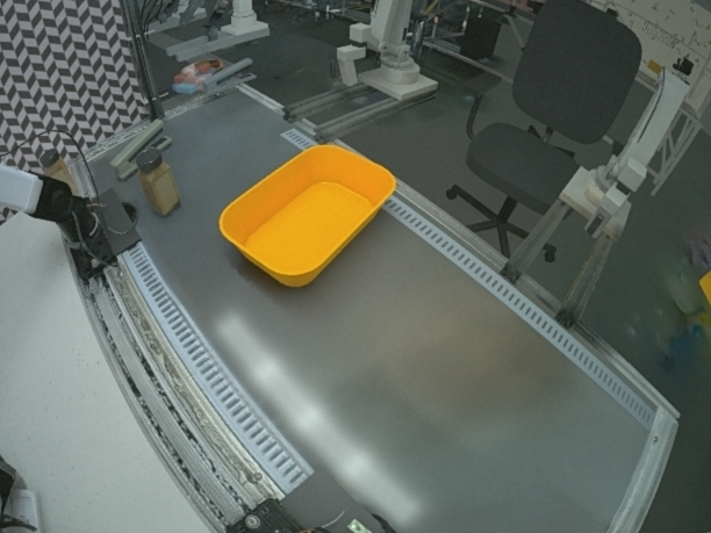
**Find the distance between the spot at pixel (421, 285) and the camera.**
0.491 m

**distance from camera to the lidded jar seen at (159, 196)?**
0.492 m

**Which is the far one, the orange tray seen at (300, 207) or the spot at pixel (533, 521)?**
The orange tray seen at (300, 207)

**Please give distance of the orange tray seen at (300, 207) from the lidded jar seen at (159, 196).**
0.231 m

